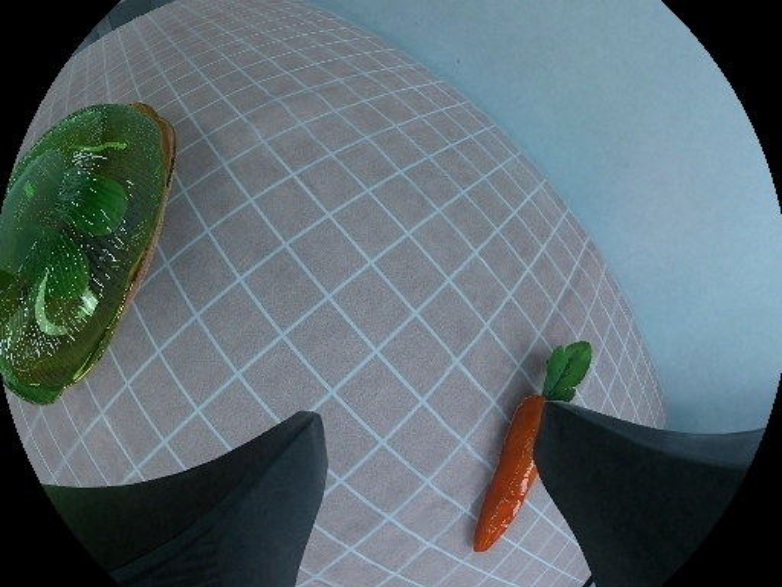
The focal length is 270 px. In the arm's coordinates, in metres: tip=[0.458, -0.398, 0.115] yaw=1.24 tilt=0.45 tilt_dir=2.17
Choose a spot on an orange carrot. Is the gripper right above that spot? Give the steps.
Orange carrot: pixel (507, 477)
Spot straight below the gripper: (364, 397)
Offset right in the picture ≈ 0.103 m
Offset up in the picture ≈ -0.069 m
Picture right, in the arm's axes = (cos(yaw), sin(yaw)) = (cos(1.24), sin(1.24)) = (0.325, 0.946)
Picture up, in the arm's axes = (-sin(yaw), cos(yaw)) = (-0.946, 0.325)
Move = offset right × picture right + offset up × picture up = 0.103 × (0.325, 0.946) + (-0.069) × (-0.946, 0.325) = (0.099, 0.075) m
New position = tip + move = (0.458, -0.398) + (0.099, 0.075) = (0.557, -0.323) m
Distance to move = √(0.099² + 0.075²) = 0.124 m
Lined up (within 0.02 m)? 0.124 ≥ 0.02, so no
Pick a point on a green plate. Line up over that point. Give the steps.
Green plate: pixel (109, 205)
Spot straight below the gripper: (364, 397)
Offset right in the picture ≈ -0.159 m
Offset up in the picture ≈ 0.087 m
Picture right, in the arm's axes = (cos(yaw), sin(yaw)) = (cos(1.24), sin(1.24)) = (0.325, 0.946)
Picture up, in the arm's axes = (-sin(yaw), cos(yaw)) = (-0.946, 0.325)
Move = offset right × picture right + offset up × picture up = -0.159 × (0.325, 0.946) + 0.087 × (-0.946, 0.325) = (-0.134, -0.122) m
New position = tip + move = (0.458, -0.398) + (-0.134, -0.122) = (0.324, -0.520) m
Distance to move = √((-0.134)² + (-0.122)²) = 0.181 m
Lined up before moving (within 0.02 m)? 0.181 ≥ 0.02, so no
